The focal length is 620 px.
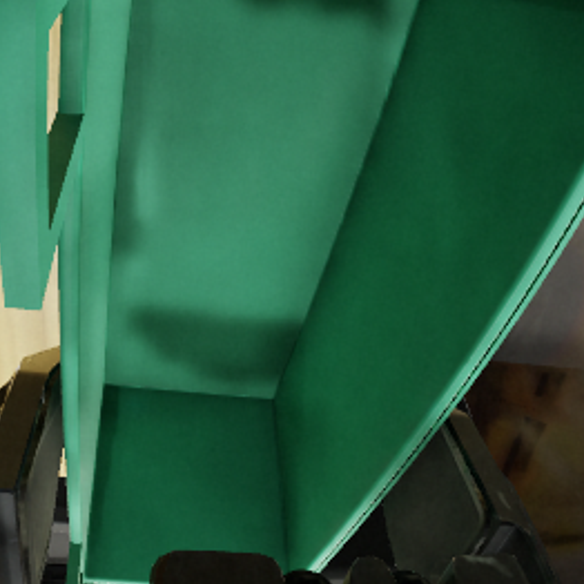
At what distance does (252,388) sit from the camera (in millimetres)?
198

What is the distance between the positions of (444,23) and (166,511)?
14.0 centimetres

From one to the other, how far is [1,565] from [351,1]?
0.118m

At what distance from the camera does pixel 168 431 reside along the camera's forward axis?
7.15 inches

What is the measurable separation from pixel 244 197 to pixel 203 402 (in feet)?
0.252

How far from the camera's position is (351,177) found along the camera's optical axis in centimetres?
14.6

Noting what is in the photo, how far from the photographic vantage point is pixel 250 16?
0.379 feet

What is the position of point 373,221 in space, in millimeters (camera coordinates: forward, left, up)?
(134, -18, 15)

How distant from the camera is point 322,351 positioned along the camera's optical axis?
0.159 m

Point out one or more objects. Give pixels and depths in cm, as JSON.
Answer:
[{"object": "green bin", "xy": [342, 128], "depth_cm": 13.6}]

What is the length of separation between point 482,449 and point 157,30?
0.325ft

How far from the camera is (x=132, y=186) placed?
140 mm

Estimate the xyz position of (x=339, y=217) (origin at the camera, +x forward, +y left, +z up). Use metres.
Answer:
(0.154, -0.012, 0.019)

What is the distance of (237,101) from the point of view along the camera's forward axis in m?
0.128

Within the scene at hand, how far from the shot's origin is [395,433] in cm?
11.1
